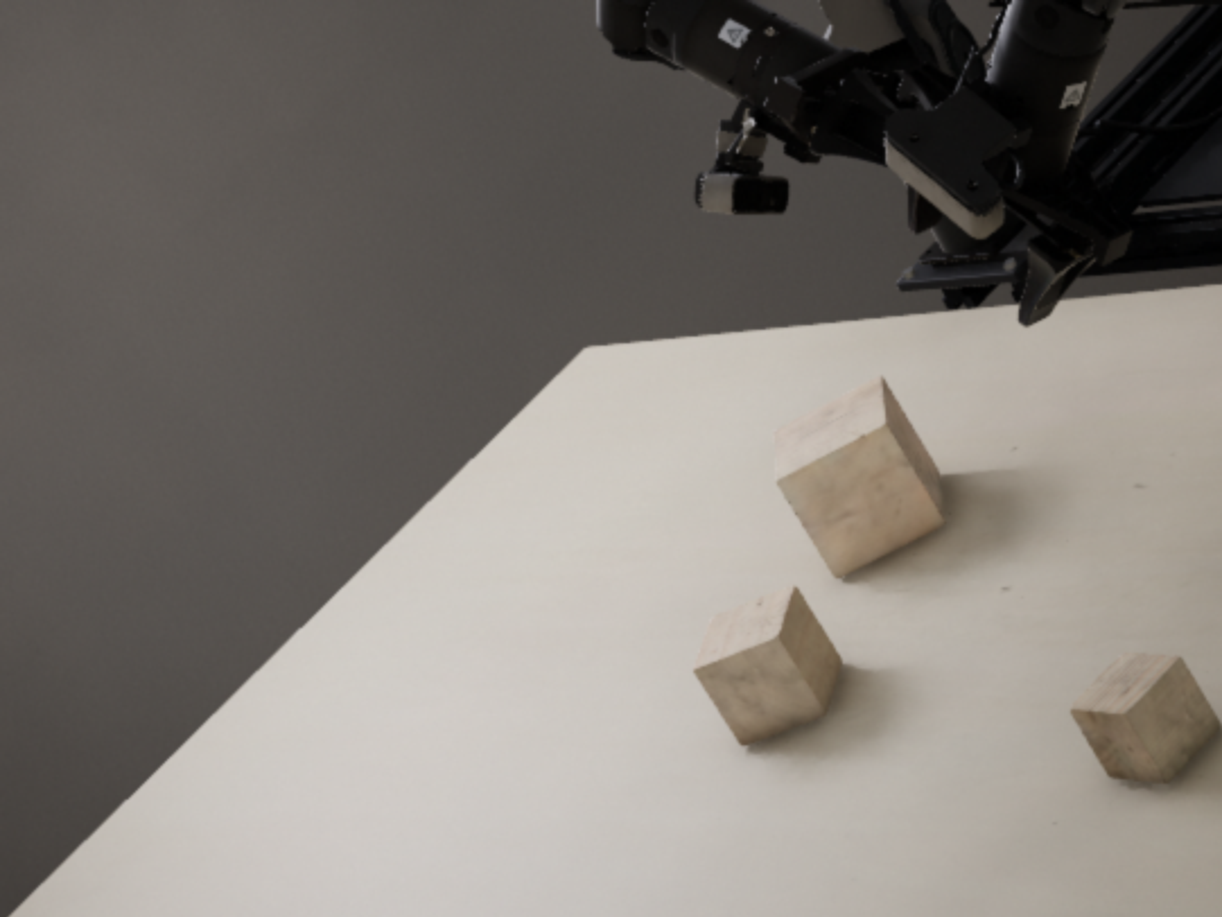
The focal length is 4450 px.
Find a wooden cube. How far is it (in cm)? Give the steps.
Pixel: (1155, 737)
Endpoints: (1092, 749), (1199, 685)
Size in pixels = sqrt((1199 - 1092)^2 + (749 - 685)^2) = 125 px
Physical size ≈ 6.8 cm
Distance = focal length * physical size / size in pixels = 4450 * 6.8 / 125 = 242.1 cm
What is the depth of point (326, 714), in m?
3.062
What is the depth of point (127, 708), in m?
3.886
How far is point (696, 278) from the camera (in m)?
4.313
